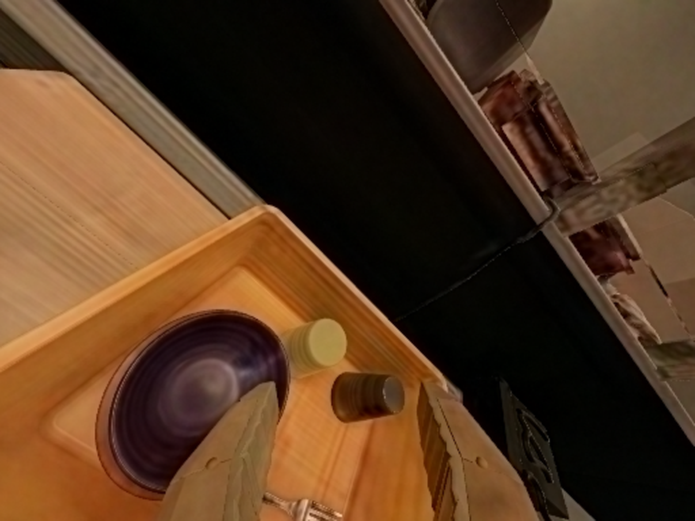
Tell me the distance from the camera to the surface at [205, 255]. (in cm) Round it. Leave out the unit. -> 23
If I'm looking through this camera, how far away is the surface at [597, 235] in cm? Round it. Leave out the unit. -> 38
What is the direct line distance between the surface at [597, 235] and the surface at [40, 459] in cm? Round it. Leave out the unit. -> 73
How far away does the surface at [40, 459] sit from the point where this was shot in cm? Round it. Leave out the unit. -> 16
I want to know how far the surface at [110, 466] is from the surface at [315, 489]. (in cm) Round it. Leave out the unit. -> 24
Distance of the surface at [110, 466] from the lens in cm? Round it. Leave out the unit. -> 17
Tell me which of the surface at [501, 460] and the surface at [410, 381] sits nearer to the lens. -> surface at [501, 460]
